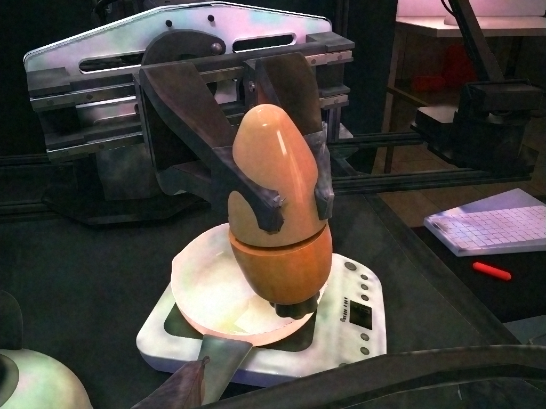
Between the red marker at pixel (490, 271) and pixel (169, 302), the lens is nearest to pixel (169, 302).
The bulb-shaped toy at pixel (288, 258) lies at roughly 0.155 metres from the camera.
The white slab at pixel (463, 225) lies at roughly 1.033 metres from the camera.
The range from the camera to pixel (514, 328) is 0.763 metres.
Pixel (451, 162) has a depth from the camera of 0.679 metres.
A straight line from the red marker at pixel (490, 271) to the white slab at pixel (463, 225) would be 0.164 metres long.
